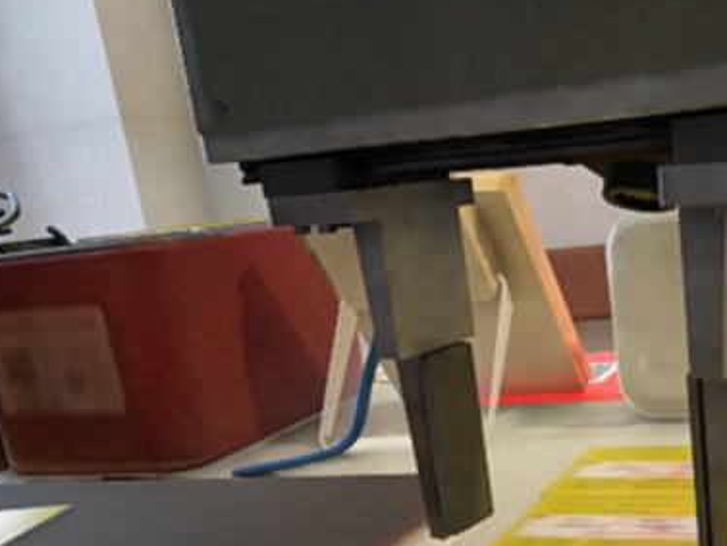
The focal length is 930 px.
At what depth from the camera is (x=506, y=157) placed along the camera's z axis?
0.169 metres

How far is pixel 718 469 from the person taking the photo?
0.502 ft

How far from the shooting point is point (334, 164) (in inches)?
7.71

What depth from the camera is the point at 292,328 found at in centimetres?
49.2

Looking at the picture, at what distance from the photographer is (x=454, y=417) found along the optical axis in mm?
207

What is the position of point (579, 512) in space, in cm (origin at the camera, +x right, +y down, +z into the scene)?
(6.7, 7.5, 28.3)

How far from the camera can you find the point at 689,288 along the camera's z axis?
0.147m

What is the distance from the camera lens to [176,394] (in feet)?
1.411

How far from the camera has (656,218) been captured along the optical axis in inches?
14.45

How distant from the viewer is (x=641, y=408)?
14.98 inches
